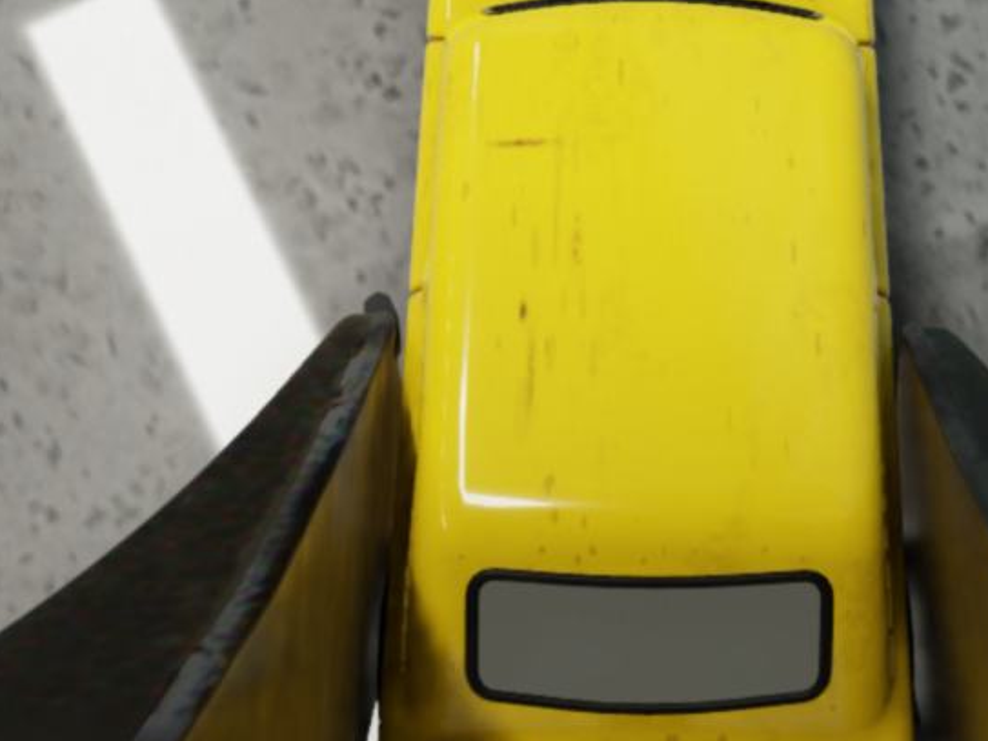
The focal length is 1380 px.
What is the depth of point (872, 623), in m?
0.099
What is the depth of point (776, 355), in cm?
9.9
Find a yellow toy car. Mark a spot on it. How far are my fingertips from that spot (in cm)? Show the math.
Where the fingertips would meet: at (647, 398), depth ≈ 12.5 cm
Yellow toy car: at (670, 248), depth ≈ 10.2 cm
Ahead = object depth - fingertip depth = 10.2 - 12.5 = -2.3 cm
Right of the fingertips ≈ 0.2 cm
Down from the fingertips ≈ -1.4 cm
Distance = sqrt(ahead^2 + right^2 + down^2) = sqrt((-2.3)^2 + 0.2^2 + (-1.4)^2) = 2.7 cm
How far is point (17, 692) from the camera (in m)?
0.070
